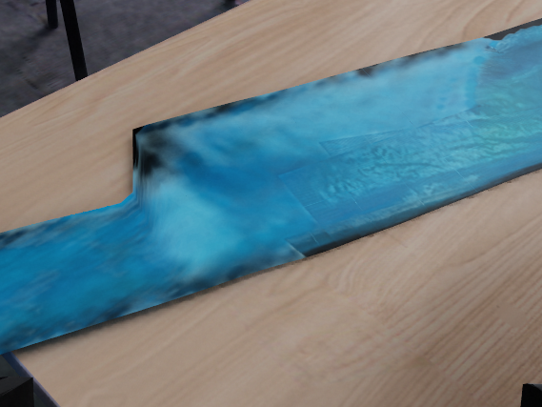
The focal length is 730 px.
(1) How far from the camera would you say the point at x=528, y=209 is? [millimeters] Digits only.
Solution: 389
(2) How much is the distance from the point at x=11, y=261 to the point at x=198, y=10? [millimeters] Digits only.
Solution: 1395
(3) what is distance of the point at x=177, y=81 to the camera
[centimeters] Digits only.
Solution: 45.6
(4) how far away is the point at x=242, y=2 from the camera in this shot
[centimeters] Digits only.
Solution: 169.0
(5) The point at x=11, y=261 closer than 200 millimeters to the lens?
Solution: No.
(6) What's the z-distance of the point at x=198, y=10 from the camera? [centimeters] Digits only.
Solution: 165.4
